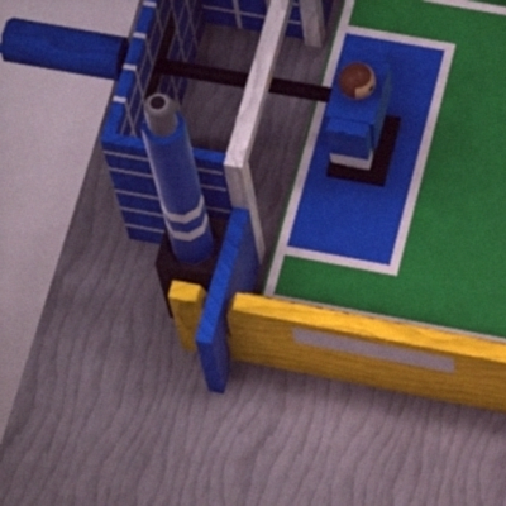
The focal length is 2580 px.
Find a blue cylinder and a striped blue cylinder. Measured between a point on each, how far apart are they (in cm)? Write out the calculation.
Blue cylinder: pixel (91, 53), depth ≈ 84.5 cm
Striped blue cylinder: pixel (172, 128), depth ≈ 74.9 cm
Offset in the image plane ≈ 4.6 cm
Depth offset = 84.5 - 74.9 = 9.6 cm
Total distance = √(offset in the image plane² + depth offset²) = √(4.6² + 9.6²) = 10.6 cm
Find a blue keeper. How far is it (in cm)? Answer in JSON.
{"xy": [348, 122], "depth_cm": 82.8}
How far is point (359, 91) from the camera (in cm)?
82.3
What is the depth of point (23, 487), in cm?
82.8
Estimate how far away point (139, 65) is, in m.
0.823
